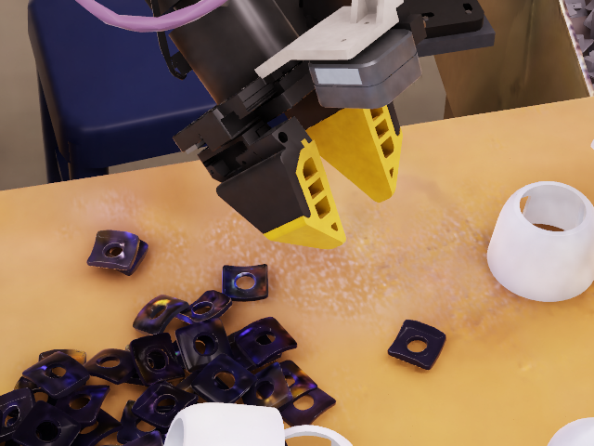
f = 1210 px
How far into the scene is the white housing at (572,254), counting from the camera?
699 mm.
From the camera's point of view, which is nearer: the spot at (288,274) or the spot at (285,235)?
The spot at (285,235).
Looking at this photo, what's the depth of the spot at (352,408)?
667 mm.
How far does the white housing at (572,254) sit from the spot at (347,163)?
142 mm.
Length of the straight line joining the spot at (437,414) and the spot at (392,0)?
229 mm.
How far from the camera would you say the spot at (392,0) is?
586 mm.
